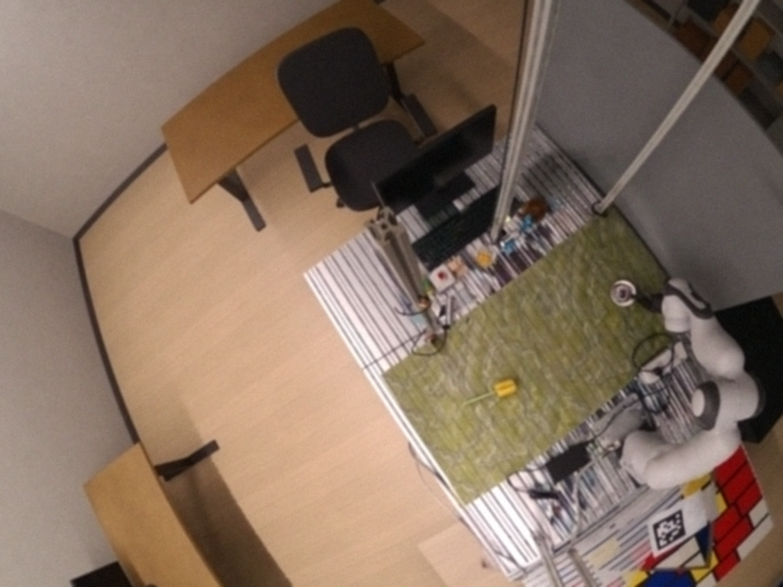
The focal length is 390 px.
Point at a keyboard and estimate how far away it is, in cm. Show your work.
Position in the image: (453, 227)
Opposite edges: (453, 214), (472, 241)
Size in the image = √((472 - 453)² + (241 - 214)²) = 33 px
Actual size ≈ 13.1 cm
Depth = focal length · actual size / size in the image = 390 · 13.1 / 33 = 154.8 cm
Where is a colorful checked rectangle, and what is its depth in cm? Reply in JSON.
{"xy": [736, 513], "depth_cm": 112.3}
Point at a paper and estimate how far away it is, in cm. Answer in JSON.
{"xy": [670, 529], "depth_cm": 119.5}
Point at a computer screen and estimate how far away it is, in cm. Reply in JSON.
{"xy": [434, 162], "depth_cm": 125.6}
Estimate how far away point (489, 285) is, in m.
1.45
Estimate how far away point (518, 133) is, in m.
0.76
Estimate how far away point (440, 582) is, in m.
1.90
